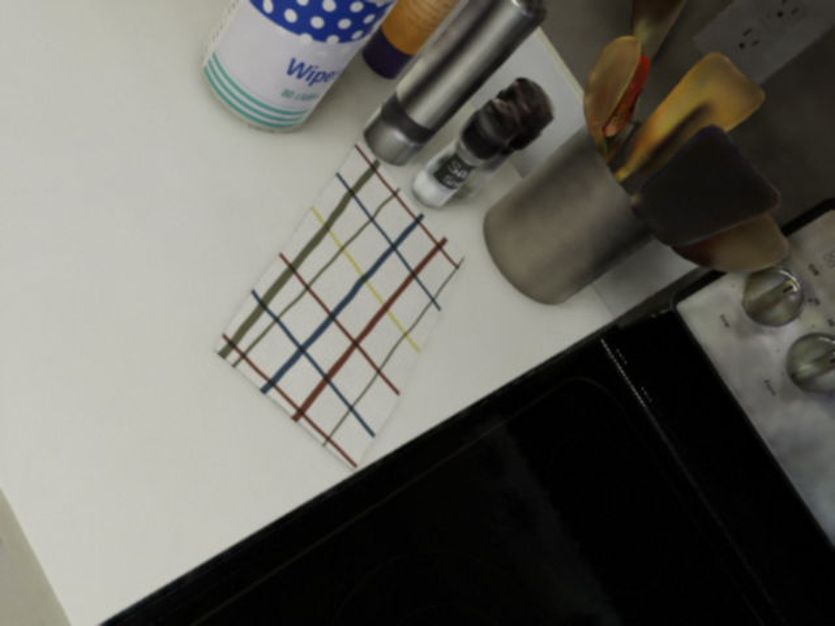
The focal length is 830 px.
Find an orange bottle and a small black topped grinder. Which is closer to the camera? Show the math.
Orange bottle: pixel (412, 21), depth: about 81.7 cm
Small black topped grinder: pixel (482, 141), depth: about 73.6 cm
Compare the depths: 73.6 < 81.7
Closer to the camera: small black topped grinder
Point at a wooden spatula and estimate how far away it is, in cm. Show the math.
Pixel: (697, 95)
Endpoints: (640, 173), (741, 72)
Apparent size = sqrt((741 - 640)^2 + (173 - 72)^2) = 143 px
Real size: about 11.2 cm
Distance = focal length * real size / apparent size = 830 * 11.2 / 143 = 65.0 cm
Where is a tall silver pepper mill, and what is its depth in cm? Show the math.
Pixel: (416, 99)
Endpoints: (429, 47), (476, 91)
Apparent size = sqrt((476 - 429)^2 + (91 - 47)^2) = 64 px
Real size: about 5.7 cm
Distance = focal length * real size / apparent size = 830 * 5.7 / 64 = 73.9 cm
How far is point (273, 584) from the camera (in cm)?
53.3
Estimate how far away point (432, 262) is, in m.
0.771
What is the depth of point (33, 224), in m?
0.552
